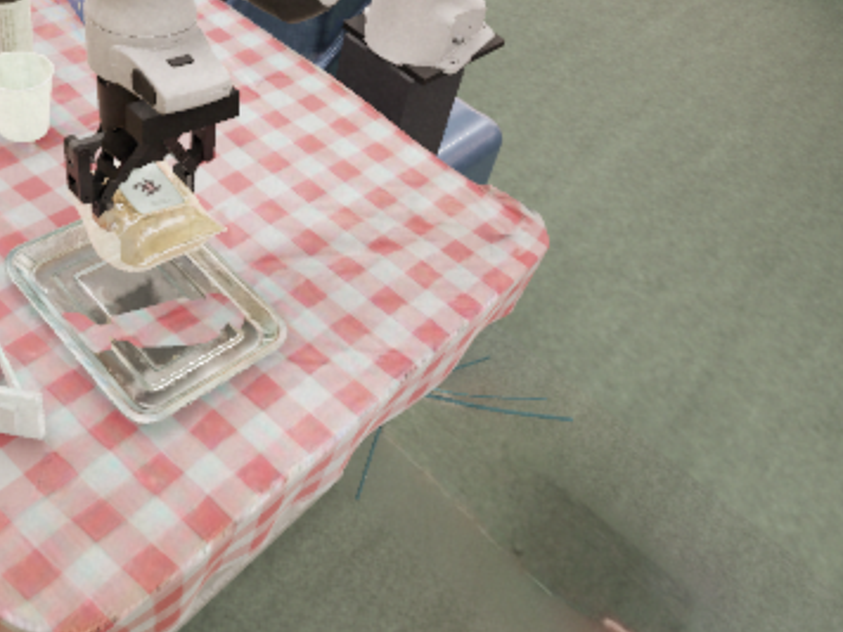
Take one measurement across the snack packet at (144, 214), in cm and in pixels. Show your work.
True size: about 9.9 cm
Endpoints: (89, 237), (193, 195)
Size in pixels = sqrt((193 - 89)^2 + (237 - 195)^2) = 112 px
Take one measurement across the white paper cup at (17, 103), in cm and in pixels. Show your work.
True size: about 10.2 cm
Endpoints: (17, 52), (17, 141)
Size in pixels = 141 - 52 = 89 px
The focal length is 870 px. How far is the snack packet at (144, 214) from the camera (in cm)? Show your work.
Depth = focal length * true size / size in pixels = 870 * 9.9 / 112 = 76.9 cm
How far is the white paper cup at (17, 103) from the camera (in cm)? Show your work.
Depth = focal length * true size / size in pixels = 870 * 10.2 / 89 = 99.7 cm
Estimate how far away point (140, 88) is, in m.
0.688
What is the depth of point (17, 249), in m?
0.876
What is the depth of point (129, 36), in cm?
67.9
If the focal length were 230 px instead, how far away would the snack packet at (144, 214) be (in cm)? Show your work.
Depth = focal length * true size / size in pixels = 230 * 9.9 / 112 = 20.3 cm
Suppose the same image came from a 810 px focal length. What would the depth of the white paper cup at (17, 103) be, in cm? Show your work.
Depth = focal length * true size / size in pixels = 810 * 10.2 / 89 = 92.8 cm
